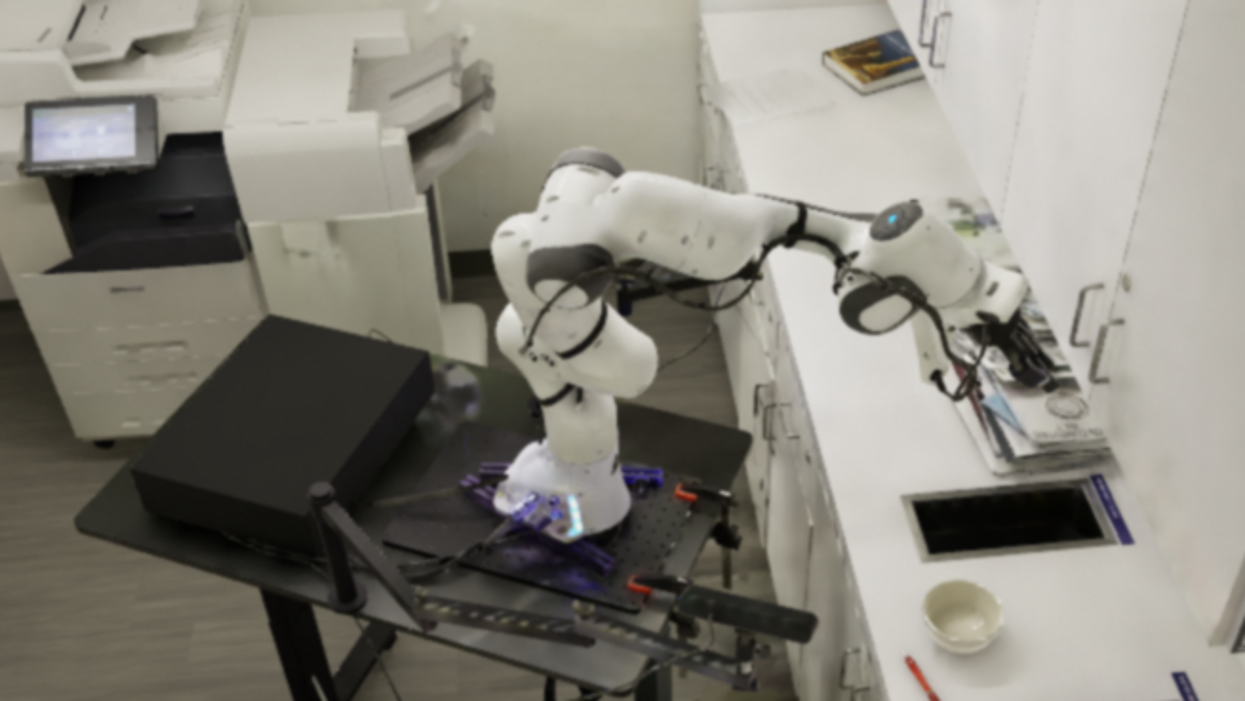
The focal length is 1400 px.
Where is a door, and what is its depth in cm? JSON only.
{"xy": [971, 27], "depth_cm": 238.0}
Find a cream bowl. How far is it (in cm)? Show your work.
Pixel: (979, 620)
Edge pixels: (925, 597), (997, 633)
Apparent span = √((997 - 925)² + (633 - 597)²) = 80 px
Real span ≈ 12.9 cm
Depth = focal length · real span / apparent span = 1400 · 12.9 / 80 = 225.8 cm
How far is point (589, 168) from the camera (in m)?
1.776
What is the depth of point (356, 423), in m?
2.368
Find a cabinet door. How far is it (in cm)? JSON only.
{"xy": [1207, 265], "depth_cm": 158.6}
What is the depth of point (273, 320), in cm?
257.0
